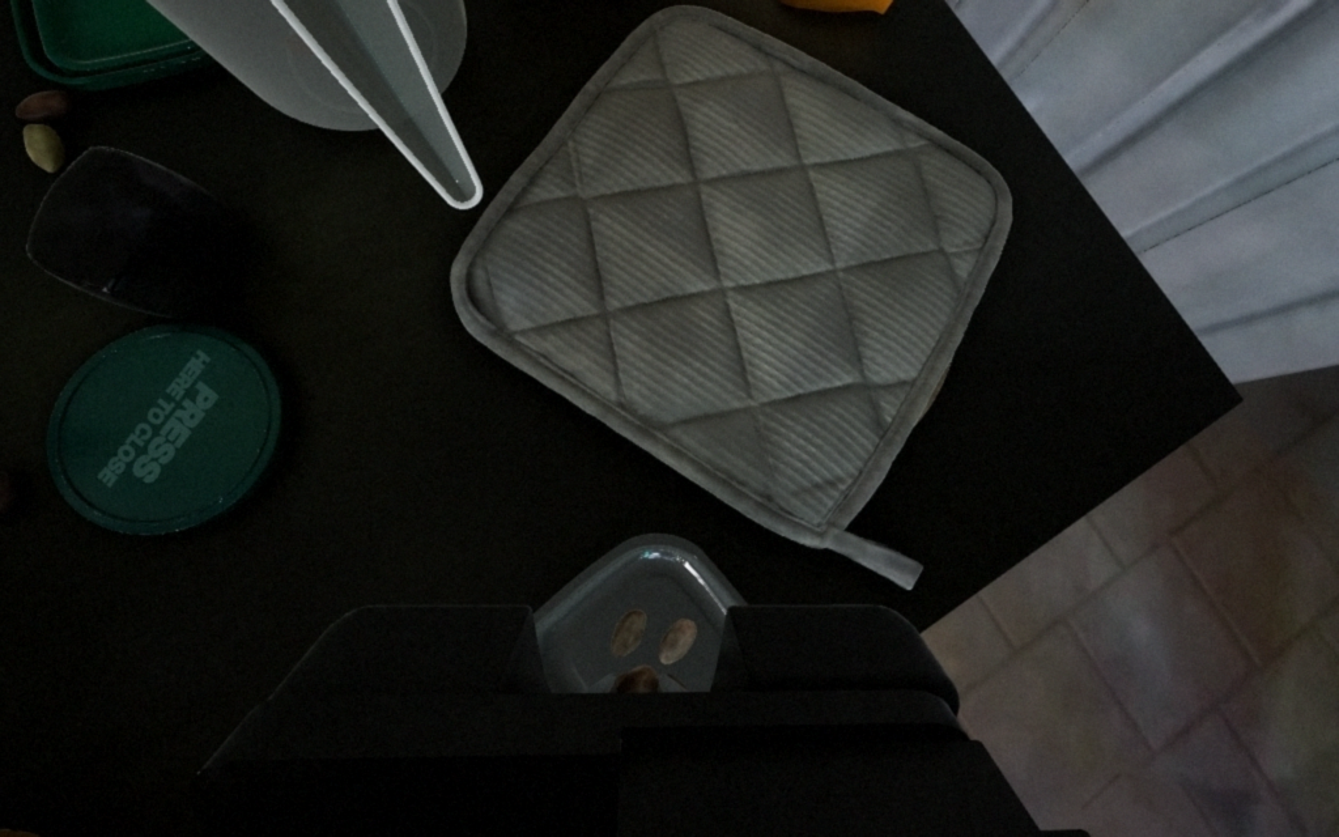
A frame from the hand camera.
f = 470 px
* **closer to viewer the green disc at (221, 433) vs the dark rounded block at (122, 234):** the dark rounded block
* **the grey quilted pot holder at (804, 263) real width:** 209mm
